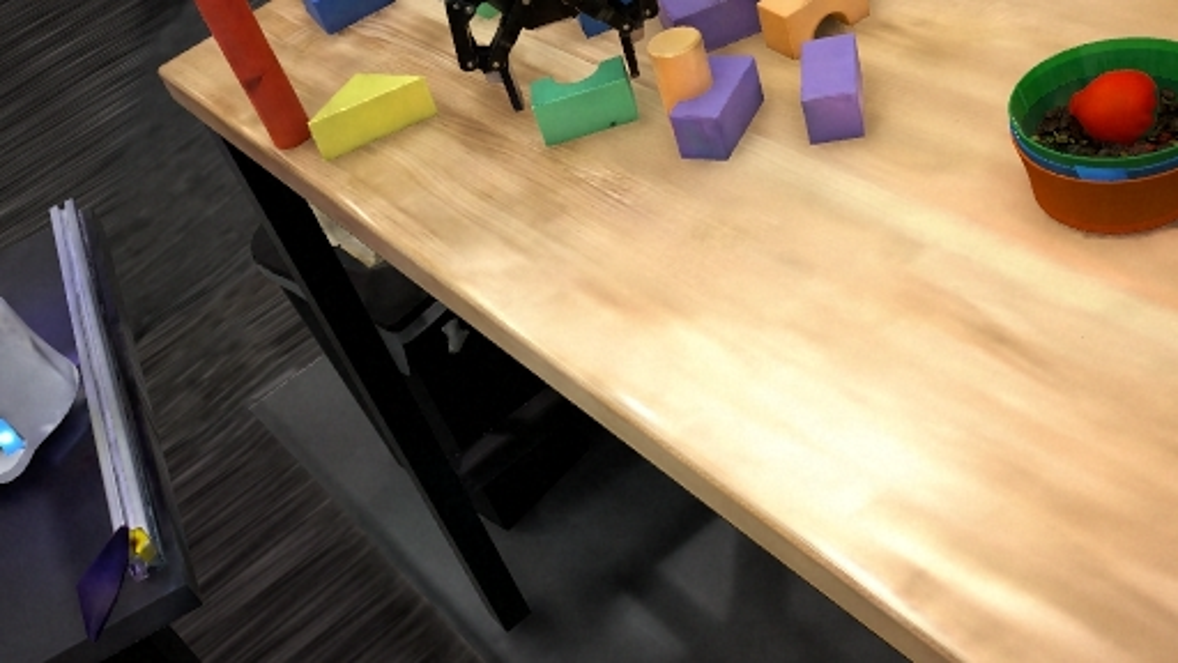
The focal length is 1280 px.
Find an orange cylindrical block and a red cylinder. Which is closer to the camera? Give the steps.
Orange cylindrical block: at (691, 79), depth ≈ 90.7 cm
Red cylinder: at (233, 33), depth ≈ 103.6 cm
Compare the depths: 90.7 < 103.6
Closer to the camera: orange cylindrical block
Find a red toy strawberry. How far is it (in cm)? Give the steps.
Position in the image: (1098, 102)
Edges: (1114, 71), (1114, 142)
Span in pixels = 142 - 71 = 71 px
Real span ≈ 4.0 cm
Depth = focal length * real span / span in pixels = 1280 * 4.0 / 71 = 72.1 cm
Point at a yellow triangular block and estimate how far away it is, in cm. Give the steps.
Position in the image: (350, 123)
Edges: (310, 131), (425, 81)
Span in pixels = sqrt((425 - 310)^2 + (131 - 81)^2) = 125 px
Real span ≈ 10.3 cm
Depth = focal length * real span / span in pixels = 1280 * 10.3 / 125 = 105.5 cm
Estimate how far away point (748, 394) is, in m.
0.741
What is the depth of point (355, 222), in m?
1.016
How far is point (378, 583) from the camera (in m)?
2.059
